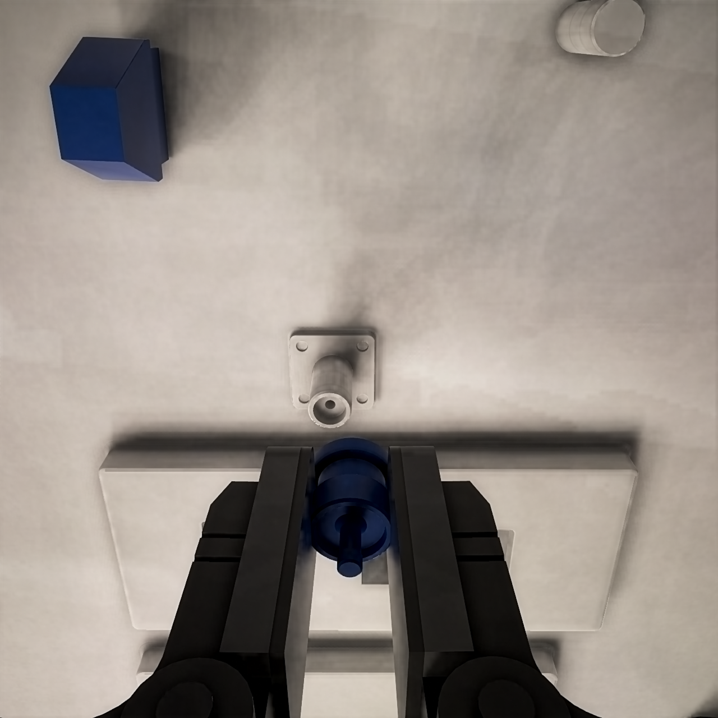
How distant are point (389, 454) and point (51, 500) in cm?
9.8

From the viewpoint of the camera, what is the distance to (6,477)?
150 mm

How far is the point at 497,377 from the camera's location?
0.14 m

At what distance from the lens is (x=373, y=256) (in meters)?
0.12

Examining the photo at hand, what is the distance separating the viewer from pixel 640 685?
18.2cm

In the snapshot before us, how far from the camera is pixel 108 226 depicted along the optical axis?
0.12 m

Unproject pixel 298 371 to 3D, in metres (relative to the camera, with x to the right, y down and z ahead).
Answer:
(-0.013, 0.003, 0.135)

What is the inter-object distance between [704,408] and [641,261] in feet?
0.13

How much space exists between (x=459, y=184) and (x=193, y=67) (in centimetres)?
5.1

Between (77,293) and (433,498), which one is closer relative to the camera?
(433,498)

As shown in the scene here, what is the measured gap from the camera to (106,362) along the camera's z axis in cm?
13.6

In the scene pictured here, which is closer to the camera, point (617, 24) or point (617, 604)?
point (617, 24)

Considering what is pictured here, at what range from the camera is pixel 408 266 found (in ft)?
0.41

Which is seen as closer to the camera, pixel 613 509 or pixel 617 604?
pixel 613 509

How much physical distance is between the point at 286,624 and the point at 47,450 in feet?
0.33

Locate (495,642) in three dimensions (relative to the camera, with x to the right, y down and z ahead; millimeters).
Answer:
(15, 31, 71)

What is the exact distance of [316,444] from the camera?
145mm
